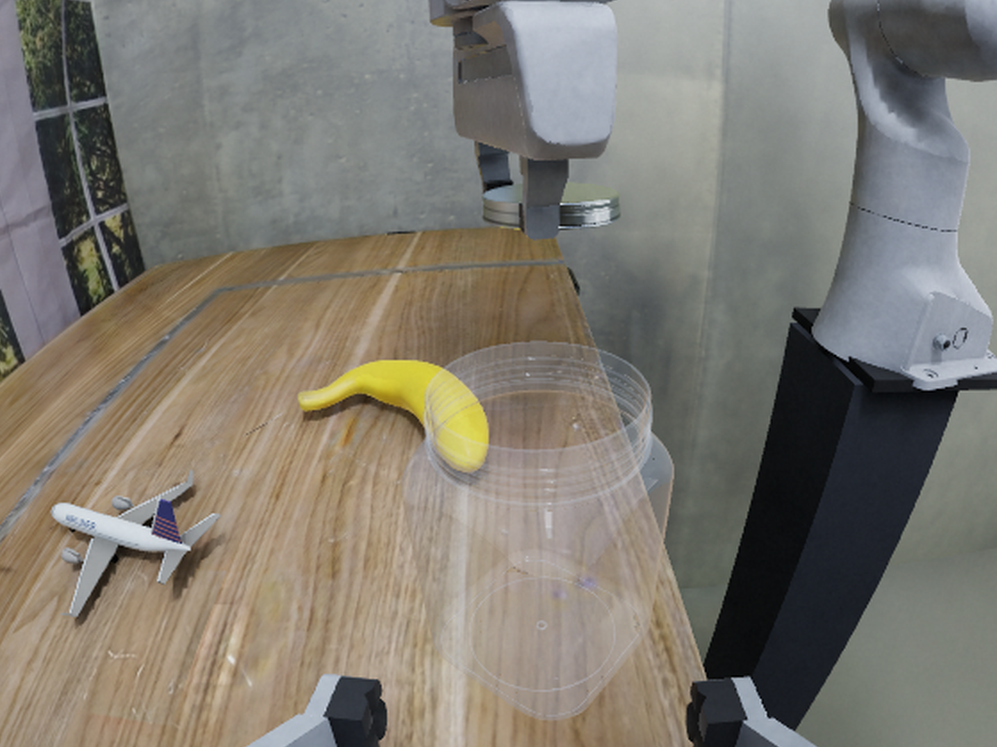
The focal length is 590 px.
Gripper aimed at the clear jar at (552,535), within 1.9 inches?

yes

Report the depth value at the clear jar at (552,535). Report lengths in inches.

~6.9 inches

Robot self-check: advance 2.9 inches in gripper direction; still short of the white toy airplane at (145,541)?

yes

Check the wrist cam and decide if the hand goes up or down to aim at the yellow banana at (393,375).

up

Fingertip proximity: the point at (257,459) or the point at (519,6)?

the point at (519,6)

I need to center on the white toy airplane at (145,541). Shift left or right?

left

